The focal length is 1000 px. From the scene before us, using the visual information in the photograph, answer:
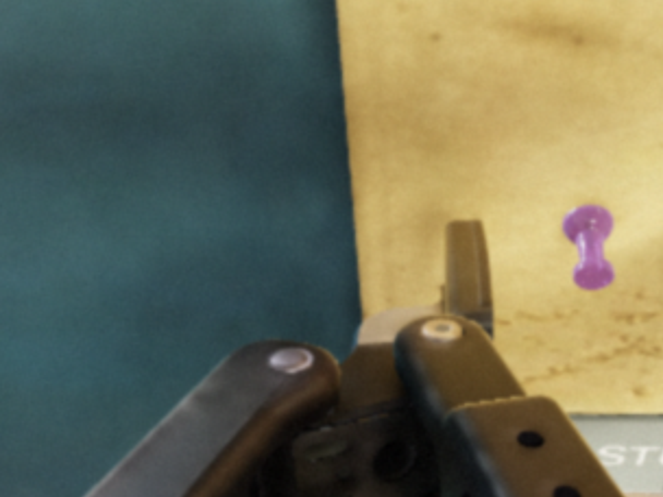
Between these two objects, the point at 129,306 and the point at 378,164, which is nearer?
the point at 378,164

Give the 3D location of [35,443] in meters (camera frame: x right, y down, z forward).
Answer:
(-0.081, 0.054, 0.276)

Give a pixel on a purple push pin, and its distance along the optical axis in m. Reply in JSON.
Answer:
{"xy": [589, 227], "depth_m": 0.171}

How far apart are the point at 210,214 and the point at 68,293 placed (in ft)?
0.142

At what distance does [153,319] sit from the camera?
0.231 metres

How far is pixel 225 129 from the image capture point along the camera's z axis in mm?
186

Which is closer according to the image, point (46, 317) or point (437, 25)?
point (437, 25)

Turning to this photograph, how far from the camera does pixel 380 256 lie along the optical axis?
0.188 m

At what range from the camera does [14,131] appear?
0.189 metres

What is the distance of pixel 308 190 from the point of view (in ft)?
0.645

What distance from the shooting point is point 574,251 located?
0.601ft

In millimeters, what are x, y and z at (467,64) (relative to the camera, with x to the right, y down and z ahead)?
(21, -28, 153)

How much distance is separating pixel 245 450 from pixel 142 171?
102 mm

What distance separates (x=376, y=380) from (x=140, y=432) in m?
0.161

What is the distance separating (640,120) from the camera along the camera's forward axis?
158mm

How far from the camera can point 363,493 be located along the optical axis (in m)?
0.122

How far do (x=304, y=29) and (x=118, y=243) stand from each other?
0.225 feet

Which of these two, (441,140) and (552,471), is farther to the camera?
(441,140)
